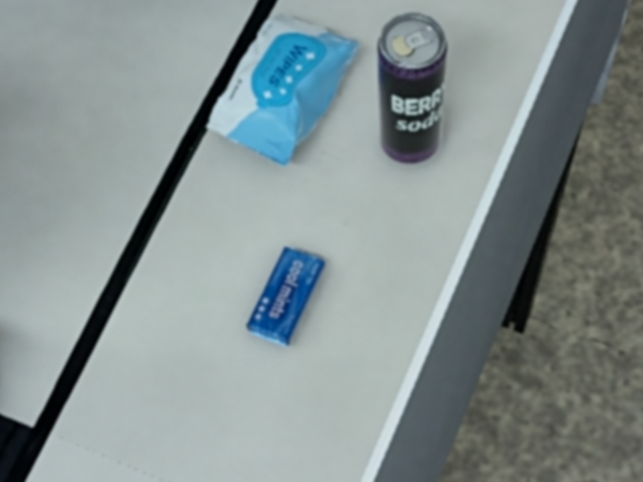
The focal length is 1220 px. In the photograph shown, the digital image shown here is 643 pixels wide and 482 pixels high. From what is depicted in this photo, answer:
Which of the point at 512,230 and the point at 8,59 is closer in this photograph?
the point at 512,230

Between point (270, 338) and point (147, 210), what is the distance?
16.8 centimetres

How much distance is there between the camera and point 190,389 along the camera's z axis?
1015mm

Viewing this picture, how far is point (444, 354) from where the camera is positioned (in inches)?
27.08

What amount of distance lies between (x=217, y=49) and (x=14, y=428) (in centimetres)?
39.9

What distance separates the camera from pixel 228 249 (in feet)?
3.51

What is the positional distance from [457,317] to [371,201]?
0.41m

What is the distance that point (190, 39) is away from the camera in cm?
116.8

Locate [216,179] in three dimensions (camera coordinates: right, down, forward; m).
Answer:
(-0.094, -0.055, 1.101)

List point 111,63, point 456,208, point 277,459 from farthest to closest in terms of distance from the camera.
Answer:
point 111,63
point 456,208
point 277,459

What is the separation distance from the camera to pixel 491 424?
1.81 metres

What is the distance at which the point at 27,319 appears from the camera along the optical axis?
41.38 inches

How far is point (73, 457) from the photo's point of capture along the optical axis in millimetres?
996

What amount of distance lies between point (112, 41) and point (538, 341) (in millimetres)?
938

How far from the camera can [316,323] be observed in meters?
1.03

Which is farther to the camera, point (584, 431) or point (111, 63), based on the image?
point (584, 431)

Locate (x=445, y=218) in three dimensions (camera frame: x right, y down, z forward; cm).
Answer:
(10.9, -1.9, 107.1)

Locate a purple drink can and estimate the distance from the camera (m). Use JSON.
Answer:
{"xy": [398, 94], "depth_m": 0.993}

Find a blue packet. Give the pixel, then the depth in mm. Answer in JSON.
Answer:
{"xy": [295, 292], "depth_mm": 1030}
